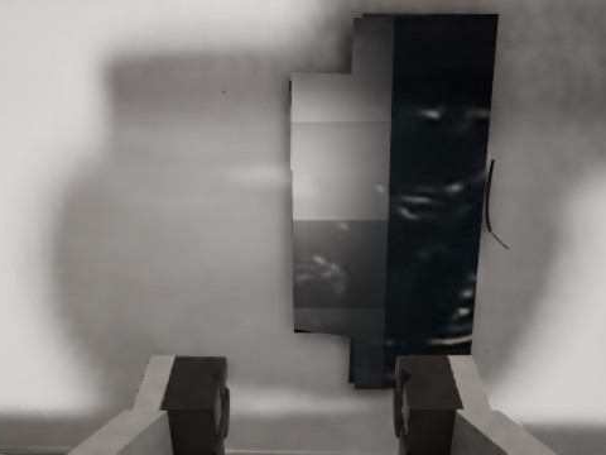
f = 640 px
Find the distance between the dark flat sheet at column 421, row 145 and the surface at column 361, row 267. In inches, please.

2.1

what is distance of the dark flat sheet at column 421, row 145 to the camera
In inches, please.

9.6

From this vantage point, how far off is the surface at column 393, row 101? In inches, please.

9.4

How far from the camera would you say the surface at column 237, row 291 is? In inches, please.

10.7

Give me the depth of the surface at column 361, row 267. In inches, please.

10.3

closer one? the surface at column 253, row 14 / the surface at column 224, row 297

surface at column 253, row 14

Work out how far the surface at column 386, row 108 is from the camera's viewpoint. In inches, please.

9.4

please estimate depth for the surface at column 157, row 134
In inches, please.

9.9

